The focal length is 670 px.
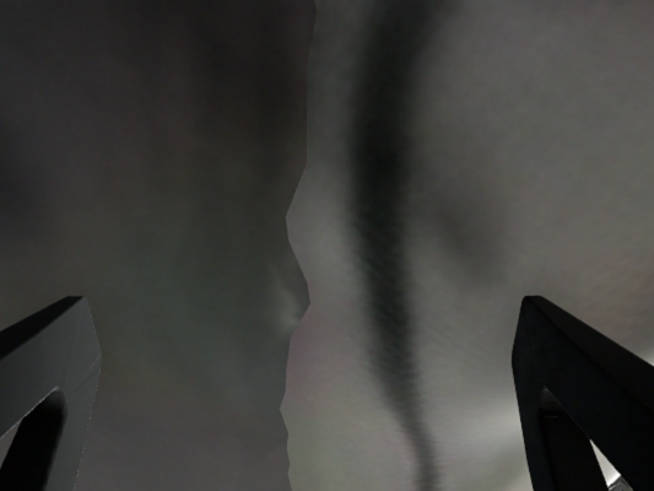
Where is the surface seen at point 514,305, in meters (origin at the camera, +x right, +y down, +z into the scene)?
(0.032, 0.010, 0.116)

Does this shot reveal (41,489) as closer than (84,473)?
Yes

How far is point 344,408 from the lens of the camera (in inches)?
6.49

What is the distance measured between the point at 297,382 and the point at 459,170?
7.8 centimetres

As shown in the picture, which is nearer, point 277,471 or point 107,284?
point 107,284

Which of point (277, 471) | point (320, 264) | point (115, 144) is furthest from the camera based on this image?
point (277, 471)

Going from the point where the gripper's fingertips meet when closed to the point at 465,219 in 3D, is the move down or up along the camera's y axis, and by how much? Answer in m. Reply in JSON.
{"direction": "up", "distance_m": 0.017}

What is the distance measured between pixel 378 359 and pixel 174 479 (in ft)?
0.231

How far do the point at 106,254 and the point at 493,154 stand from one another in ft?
0.220

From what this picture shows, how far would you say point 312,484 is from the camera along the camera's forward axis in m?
0.206

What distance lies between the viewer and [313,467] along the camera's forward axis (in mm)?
197

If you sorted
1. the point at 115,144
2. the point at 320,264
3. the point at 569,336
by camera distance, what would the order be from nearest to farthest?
the point at 569,336 → the point at 115,144 → the point at 320,264

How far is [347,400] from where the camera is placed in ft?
0.530

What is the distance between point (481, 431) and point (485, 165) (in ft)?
0.293

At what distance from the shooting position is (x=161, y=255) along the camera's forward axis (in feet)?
0.379

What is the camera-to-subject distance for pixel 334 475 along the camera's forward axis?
0.198 m

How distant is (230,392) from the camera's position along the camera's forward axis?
0.137 m

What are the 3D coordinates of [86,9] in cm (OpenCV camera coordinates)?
(-3.4, -3.4, 9.6)

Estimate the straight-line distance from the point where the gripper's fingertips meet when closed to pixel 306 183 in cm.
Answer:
2.5

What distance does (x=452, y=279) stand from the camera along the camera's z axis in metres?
0.116

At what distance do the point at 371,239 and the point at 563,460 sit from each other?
0.156 feet

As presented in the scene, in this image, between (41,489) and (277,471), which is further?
(277,471)

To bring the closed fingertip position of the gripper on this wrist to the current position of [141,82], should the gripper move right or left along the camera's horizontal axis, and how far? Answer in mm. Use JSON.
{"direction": "left", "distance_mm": 24}

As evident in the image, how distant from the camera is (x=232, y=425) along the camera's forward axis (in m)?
0.149

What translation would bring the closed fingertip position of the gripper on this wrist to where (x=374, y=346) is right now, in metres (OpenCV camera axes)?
(0.013, 0.008, 0.032)

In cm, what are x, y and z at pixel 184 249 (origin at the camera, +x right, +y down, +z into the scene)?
(-2.4, 0.1, 11.3)

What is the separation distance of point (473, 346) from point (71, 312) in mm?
71
